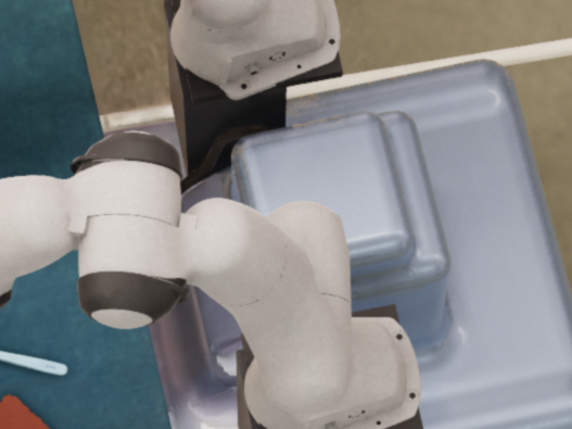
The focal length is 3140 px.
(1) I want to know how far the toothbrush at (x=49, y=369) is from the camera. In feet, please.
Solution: 13.2 feet.
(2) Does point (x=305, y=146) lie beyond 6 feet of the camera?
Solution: Yes.
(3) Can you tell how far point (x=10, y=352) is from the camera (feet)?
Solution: 13.3 feet.
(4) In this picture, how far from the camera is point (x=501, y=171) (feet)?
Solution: 14.8 feet.
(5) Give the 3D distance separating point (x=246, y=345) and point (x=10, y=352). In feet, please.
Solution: 1.0 feet.
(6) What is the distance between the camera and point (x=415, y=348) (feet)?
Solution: 14.5 feet.
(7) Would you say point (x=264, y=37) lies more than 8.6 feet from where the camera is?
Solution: Yes.
